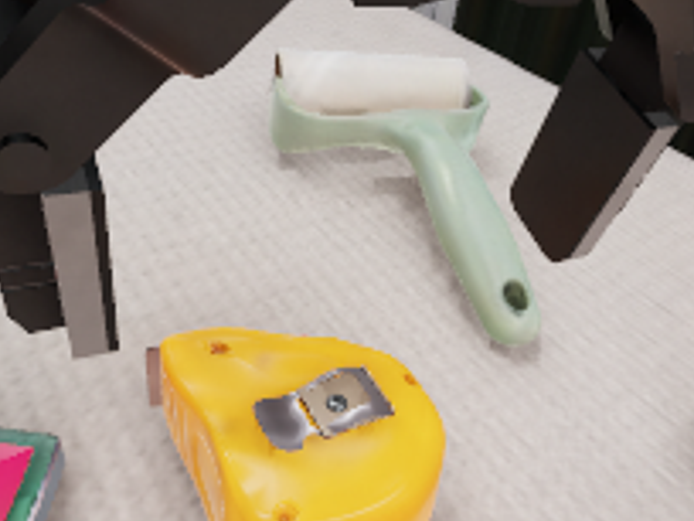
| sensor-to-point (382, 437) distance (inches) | 7 |
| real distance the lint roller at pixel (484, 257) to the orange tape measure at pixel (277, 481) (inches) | 5 |
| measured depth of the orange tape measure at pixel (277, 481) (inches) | 6 |
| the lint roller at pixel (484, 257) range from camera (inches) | 11 |
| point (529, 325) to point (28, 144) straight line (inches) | 8 |
